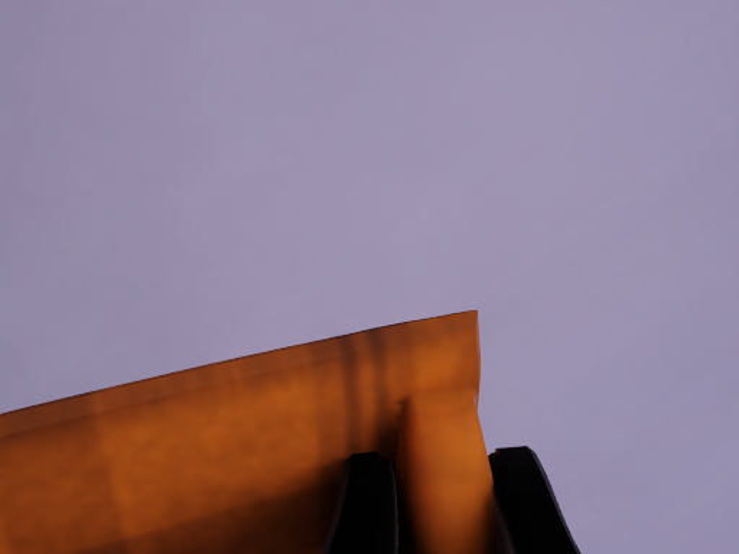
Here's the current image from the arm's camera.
**what is distance between the point at (x=108, y=472) and the point at (x=703, y=31)
(Unit: centimetres)**
Approx. 67.9 centimetres

**distance camera the point at (x=580, y=48)
(Unit: centimetres)**
Approx. 66.5 centimetres

**The point at (x=224, y=440) is how far from the camera, in centimetres?**
Approx. 11.3 centimetres

